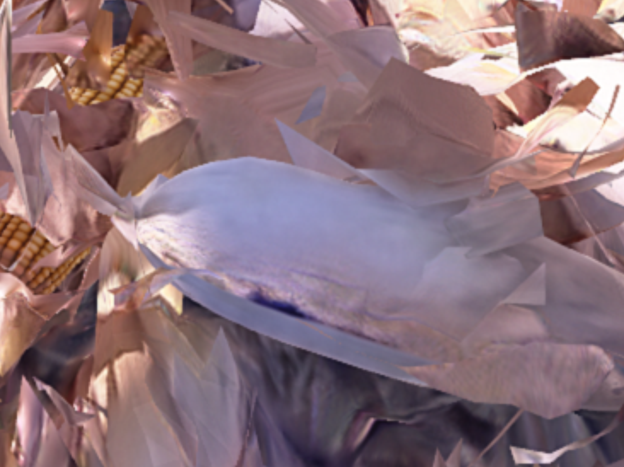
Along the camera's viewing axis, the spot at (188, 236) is 1027 millimeters out.
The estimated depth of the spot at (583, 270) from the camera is 1042 millimeters.
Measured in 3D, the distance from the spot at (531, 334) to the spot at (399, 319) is 57 millimeters.
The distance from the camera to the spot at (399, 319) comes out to 1018 millimeters.
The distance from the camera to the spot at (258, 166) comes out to 1035 millimeters.
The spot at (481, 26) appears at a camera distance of 1140 millimeters.
